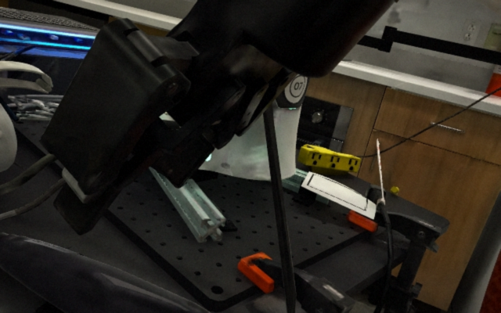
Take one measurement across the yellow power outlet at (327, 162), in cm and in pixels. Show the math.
Physical size ≈ 4.1 cm
Endpoints: (325, 174), (331, 151)
Size in the image = √((331 − 325)² + (174 − 151)²) = 24 px
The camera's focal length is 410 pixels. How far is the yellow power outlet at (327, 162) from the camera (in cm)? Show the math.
Distance = focal length × physical size / size in the image = 410 × 4.1 / 24 = 70.0 cm
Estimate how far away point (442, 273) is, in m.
1.49
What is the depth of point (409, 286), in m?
0.50
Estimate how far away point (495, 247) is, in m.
1.45
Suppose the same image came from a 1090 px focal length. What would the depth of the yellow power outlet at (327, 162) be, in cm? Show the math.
Distance = focal length × physical size / size in the image = 1090 × 4.1 / 24 = 186.2 cm
